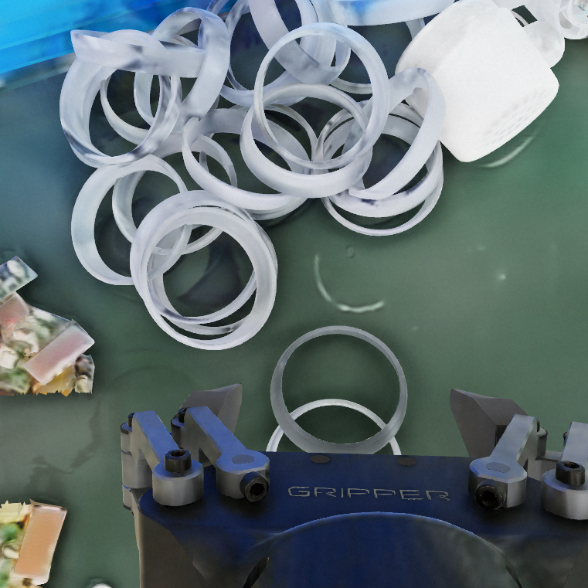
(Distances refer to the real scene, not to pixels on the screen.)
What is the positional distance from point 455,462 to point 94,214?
0.22 metres

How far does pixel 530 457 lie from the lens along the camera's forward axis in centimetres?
14.5

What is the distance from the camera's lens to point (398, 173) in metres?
0.25

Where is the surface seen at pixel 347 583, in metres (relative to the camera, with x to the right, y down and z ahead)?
(0.007, 0.036, 0.075)

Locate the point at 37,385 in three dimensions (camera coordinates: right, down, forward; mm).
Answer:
(-119, 42, 275)

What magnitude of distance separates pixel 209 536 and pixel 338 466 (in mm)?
38

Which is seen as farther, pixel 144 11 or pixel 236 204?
pixel 144 11

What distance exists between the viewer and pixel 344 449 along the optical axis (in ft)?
0.82

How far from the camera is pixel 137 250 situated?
0.839 feet

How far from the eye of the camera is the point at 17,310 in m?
0.29

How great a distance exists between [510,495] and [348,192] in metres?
0.18

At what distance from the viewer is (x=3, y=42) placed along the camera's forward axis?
0.962 ft

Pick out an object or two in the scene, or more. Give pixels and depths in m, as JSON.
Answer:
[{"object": "grey ring", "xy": [309, 441], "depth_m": 0.253}]

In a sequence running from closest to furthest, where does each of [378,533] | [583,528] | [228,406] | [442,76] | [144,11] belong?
[378,533] < [583,528] < [228,406] < [442,76] < [144,11]

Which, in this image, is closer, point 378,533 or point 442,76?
point 378,533

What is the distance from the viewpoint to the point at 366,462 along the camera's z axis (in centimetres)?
13.7

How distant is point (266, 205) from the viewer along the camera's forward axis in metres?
0.27

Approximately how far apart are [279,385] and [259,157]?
3.98 inches
